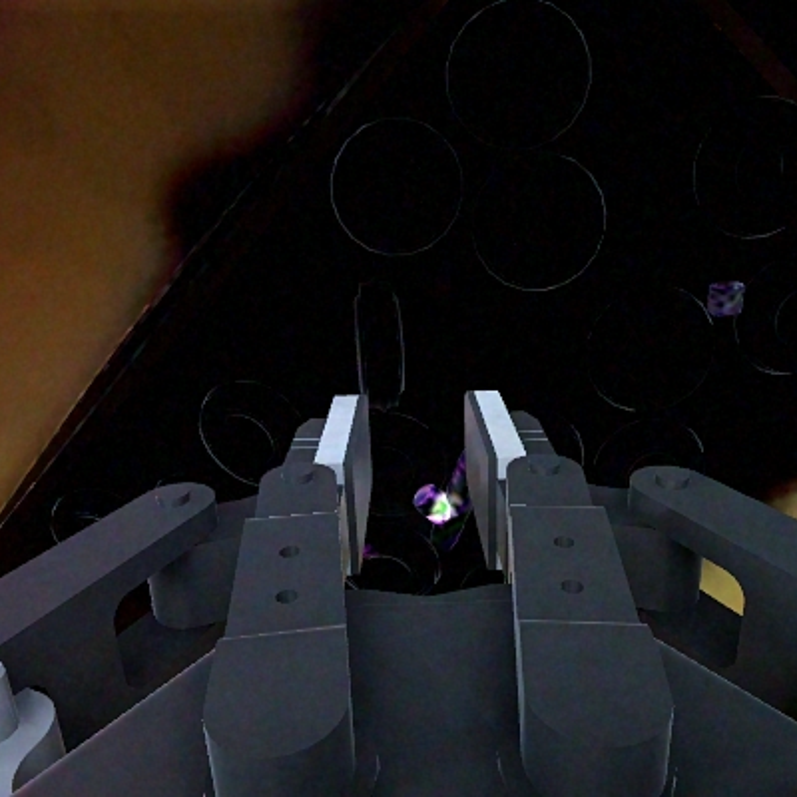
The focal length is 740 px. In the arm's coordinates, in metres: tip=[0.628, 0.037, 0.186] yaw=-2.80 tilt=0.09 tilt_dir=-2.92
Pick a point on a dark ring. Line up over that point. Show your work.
Dark ring: pixel (495, 198)
Spot straight below the gripper: (382, 317)
Offset right in the picture ≈ 0.046 m
Offset up in the picture ≈ 0.037 m
Picture right, in the arm's axes = (cos(yaw), sin(yaw)) = (cos(-2.80), sin(-2.80)) = (-0.942, -0.335)
Picture up, in the arm's axes = (-sin(yaw), cos(yaw)) = (0.335, -0.942)
Move = offset right * picture right + offset up * picture up = 0.046 * (-0.942, -0.335) + 0.037 * (0.335, -0.942) = (-0.031, -0.050) m
New position = tip + move = (0.628, 0.037) + (-0.031, -0.050) = (0.597, -0.013) m
Distance to move = sqrt((-0.031)^2 + (-0.050)^2) = 0.059 m
Already lined up (within 0.02 m)? 0.059 >= 0.02, so no
